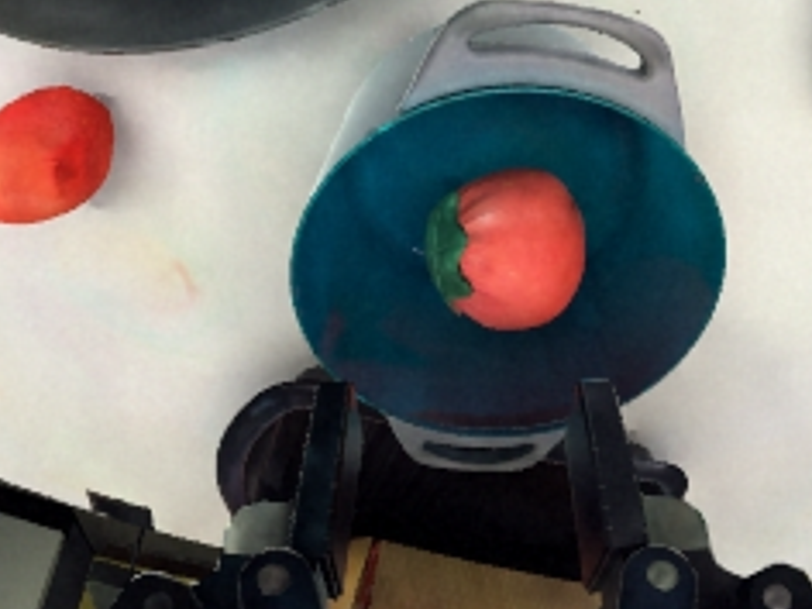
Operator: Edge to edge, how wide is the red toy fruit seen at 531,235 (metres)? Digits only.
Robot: 0.053
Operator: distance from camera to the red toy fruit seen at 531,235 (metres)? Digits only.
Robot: 0.186
